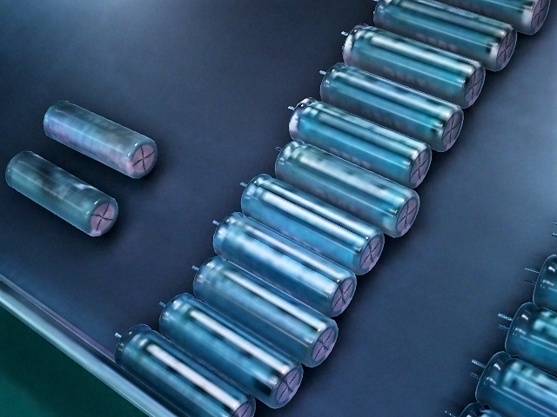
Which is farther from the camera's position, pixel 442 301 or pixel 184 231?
pixel 184 231

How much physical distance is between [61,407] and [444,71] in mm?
145

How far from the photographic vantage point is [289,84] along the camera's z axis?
25.6 cm

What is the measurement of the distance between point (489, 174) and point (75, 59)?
0.514 ft

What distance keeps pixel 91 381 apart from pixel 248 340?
57 millimetres

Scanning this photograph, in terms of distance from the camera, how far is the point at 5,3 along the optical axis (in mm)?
320

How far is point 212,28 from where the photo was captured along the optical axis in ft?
0.91

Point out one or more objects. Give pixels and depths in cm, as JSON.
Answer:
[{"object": "capacitor", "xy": [274, 371], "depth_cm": 20.0}]

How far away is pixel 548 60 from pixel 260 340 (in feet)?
0.37

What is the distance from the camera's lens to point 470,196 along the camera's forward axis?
8.64 inches

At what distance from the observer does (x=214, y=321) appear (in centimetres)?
21.3

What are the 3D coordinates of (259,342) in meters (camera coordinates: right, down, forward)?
(-0.005, 0.034, 0.207)

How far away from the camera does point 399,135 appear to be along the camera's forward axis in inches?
8.61

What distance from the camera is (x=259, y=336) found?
0.21 meters

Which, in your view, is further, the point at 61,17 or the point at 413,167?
the point at 61,17

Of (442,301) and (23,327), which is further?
(23,327)

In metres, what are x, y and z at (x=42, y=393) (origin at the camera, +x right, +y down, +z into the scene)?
(-0.070, 0.055, 0.239)

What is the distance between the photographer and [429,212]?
22.1 centimetres
